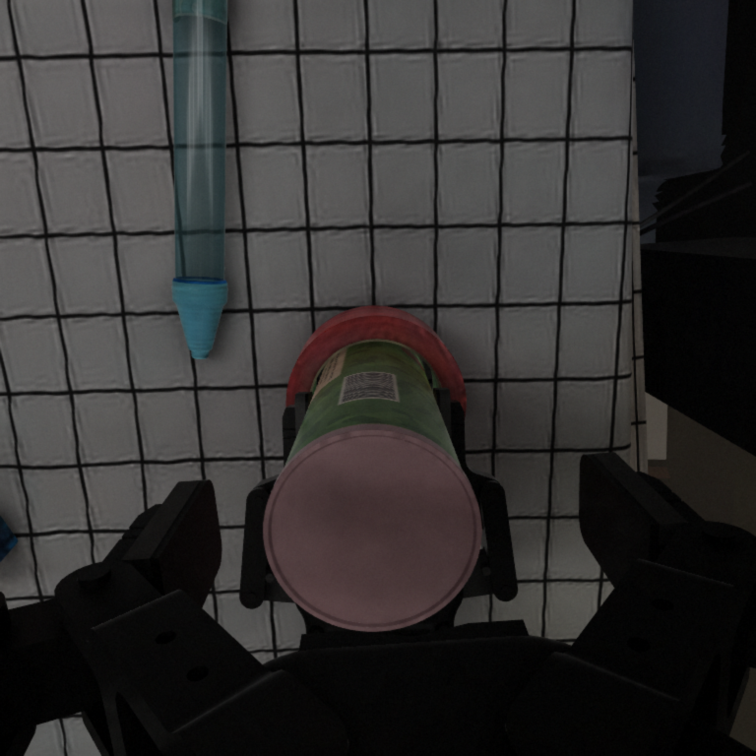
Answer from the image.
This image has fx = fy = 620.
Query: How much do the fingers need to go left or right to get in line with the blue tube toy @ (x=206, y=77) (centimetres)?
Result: 9.0 centimetres to the left.
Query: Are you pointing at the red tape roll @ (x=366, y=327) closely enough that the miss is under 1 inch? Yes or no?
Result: Yes.
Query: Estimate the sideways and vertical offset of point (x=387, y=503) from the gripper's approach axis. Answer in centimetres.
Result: 0.2 centimetres to the left / 1.6 centimetres down.
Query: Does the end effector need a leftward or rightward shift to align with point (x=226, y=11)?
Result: Left.
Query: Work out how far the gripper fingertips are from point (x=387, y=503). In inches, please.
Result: 1.3 inches.
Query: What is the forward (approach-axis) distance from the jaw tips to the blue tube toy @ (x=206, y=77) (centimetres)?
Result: 20.9 centimetres.
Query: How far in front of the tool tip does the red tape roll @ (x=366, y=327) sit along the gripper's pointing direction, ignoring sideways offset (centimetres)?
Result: 19.2 centimetres.
